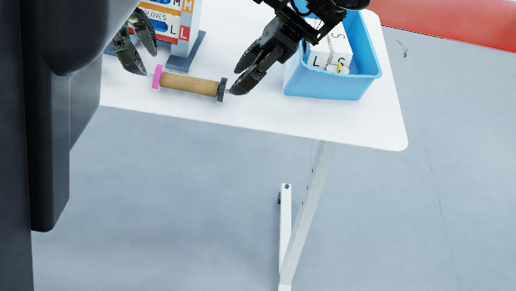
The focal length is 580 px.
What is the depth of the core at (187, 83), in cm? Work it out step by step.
Actual span: about 11.0 cm
Opposite edges: (160, 78), (217, 89)
Apparent span = sqrt((217 - 160)^2 + (89 - 78)^2) = 58 px
Distance = focal length * actual span / apparent span = 580 * 11.0 / 58 = 110.0 cm
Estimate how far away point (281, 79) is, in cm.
127.1
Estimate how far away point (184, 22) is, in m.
1.178
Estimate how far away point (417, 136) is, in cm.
255.6
